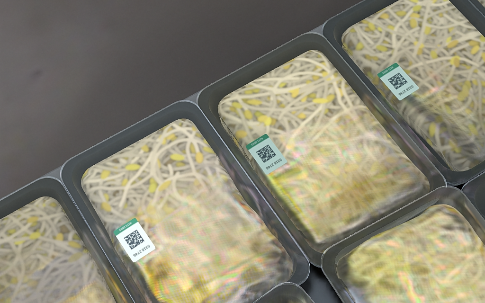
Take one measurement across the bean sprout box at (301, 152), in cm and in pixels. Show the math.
True size ≈ 12.2 cm
Edge pixels: (255, 186), (377, 99)
Apparent size = sqrt((377 - 255)^2 + (186 - 99)^2) = 150 px
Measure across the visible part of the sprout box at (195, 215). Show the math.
True size ≈ 12.2 cm
Edge pixels: (112, 265), (252, 181)
Apparent size = sqrt((252 - 112)^2 + (265 - 181)^2) = 163 px
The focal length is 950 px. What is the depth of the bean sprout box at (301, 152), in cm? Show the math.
Distance = focal length * true size / apparent size = 950 * 12.2 / 150 = 77.3 cm
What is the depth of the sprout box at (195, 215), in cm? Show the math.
Distance = focal length * true size / apparent size = 950 * 12.2 / 163 = 71.1 cm
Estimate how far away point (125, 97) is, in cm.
177.8
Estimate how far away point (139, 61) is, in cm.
181.8
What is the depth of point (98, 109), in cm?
176.8
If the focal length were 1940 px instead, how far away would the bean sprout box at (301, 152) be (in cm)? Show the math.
Distance = focal length * true size / apparent size = 1940 * 12.2 / 150 = 157.8 cm
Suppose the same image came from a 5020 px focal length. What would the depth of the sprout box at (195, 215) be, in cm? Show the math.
Distance = focal length * true size / apparent size = 5020 * 12.2 / 163 = 375.7 cm
